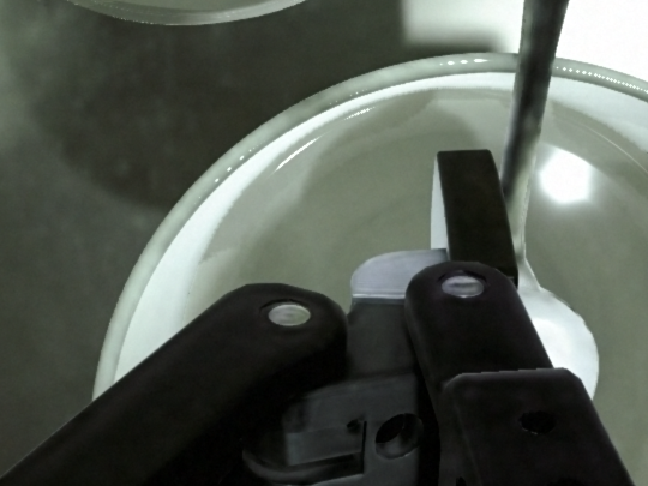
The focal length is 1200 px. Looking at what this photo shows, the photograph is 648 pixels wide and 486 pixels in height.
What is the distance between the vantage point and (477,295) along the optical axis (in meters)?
0.12

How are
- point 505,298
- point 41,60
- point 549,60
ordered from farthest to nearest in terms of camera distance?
point 41,60 > point 549,60 > point 505,298

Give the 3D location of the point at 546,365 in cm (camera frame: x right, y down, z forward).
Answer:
(2.1, 1.1, 11.1)

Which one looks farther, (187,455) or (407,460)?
(407,460)

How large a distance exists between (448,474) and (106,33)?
15.2 centimetres

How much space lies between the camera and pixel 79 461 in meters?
0.10

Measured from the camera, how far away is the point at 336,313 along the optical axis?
0.12 m

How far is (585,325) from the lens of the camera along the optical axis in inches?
7.52

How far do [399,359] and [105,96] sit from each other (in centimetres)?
13.1

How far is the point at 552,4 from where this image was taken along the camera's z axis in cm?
14.4

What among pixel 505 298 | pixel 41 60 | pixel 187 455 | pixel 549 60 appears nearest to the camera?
pixel 187 455

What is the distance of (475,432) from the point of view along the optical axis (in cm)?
9.6

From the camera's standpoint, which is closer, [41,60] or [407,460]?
[407,460]

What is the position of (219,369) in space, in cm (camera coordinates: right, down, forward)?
(-1.0, 1.2, 11.1)

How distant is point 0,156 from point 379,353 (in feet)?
0.45

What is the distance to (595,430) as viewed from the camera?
9.5cm

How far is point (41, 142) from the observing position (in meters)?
0.24

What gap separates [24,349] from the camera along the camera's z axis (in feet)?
0.81

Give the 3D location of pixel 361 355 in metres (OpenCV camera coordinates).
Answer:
(0.004, 0.012, 0.123)

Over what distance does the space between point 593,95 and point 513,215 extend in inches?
0.82

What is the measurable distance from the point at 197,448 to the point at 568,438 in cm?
3.1

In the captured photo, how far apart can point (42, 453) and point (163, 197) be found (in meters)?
0.14
